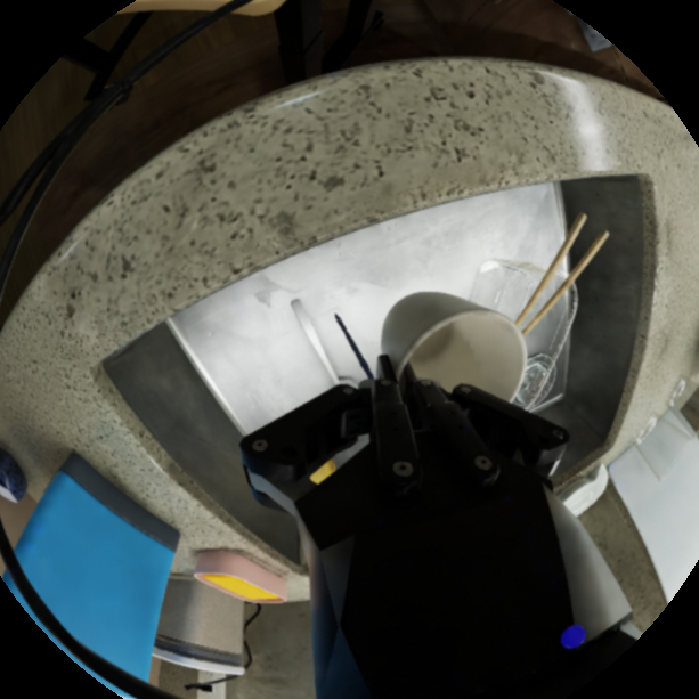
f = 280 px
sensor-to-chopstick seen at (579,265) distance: 22 centimeters
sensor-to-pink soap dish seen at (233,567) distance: 24 centimeters
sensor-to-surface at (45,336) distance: 13 centimeters
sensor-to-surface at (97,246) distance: 11 centimeters
